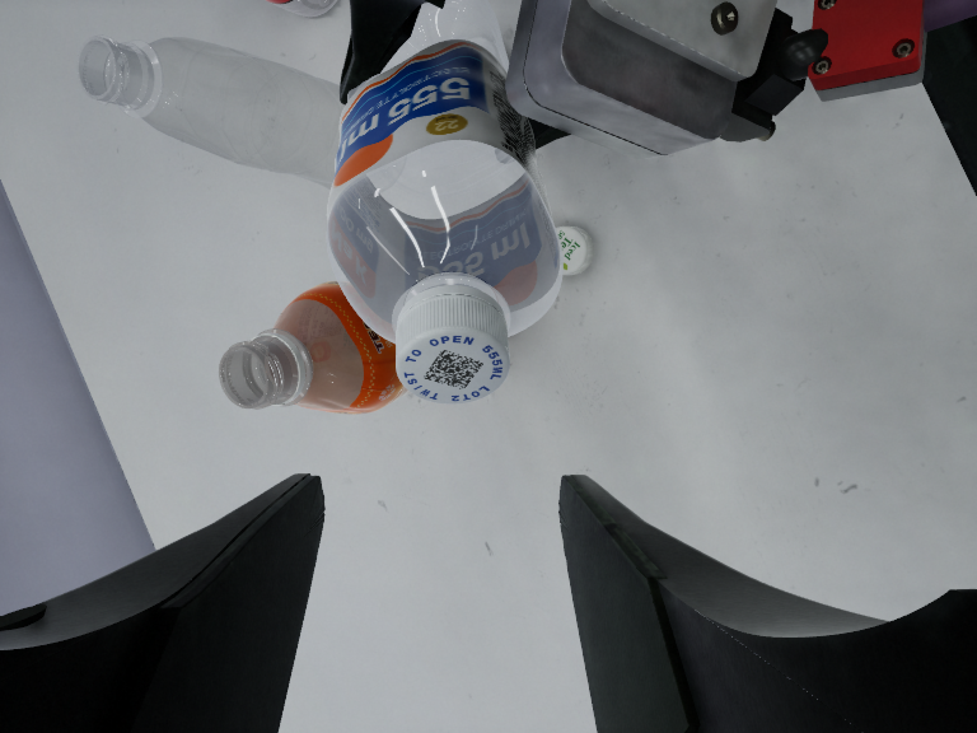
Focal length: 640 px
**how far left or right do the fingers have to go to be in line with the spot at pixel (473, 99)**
Right: 1.1 centimetres

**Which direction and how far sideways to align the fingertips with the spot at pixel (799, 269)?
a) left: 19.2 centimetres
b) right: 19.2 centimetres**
b)

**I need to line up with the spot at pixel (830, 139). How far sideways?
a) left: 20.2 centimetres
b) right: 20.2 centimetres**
b)

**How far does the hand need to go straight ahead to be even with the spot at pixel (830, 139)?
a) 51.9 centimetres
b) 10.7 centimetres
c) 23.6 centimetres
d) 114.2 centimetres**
c)

